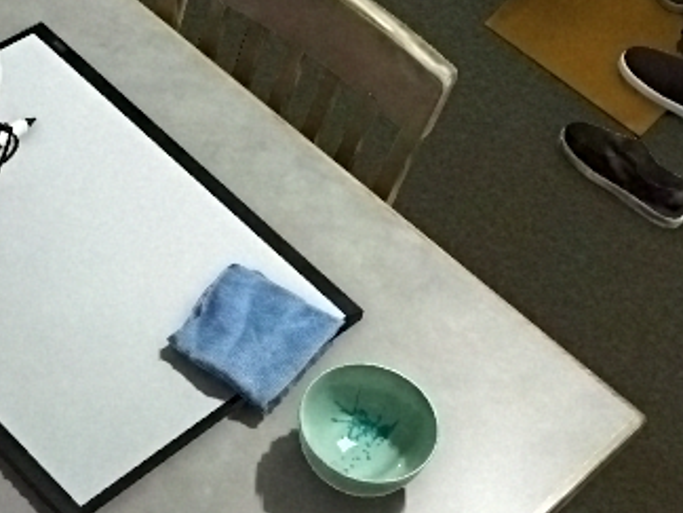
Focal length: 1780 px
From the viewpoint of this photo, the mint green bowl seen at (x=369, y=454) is 1.9 m away.
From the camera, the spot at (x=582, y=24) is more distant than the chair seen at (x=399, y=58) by 1.4 m.
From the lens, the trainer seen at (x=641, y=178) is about 3.3 m away.
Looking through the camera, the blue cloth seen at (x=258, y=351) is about 1.9 m away.
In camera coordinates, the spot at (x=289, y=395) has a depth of 2.0 m.
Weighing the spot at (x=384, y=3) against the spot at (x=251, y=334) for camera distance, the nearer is the spot at (x=251, y=334).
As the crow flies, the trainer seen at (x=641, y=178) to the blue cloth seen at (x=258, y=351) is 1.5 m.
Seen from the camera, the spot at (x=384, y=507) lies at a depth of 1.9 m.
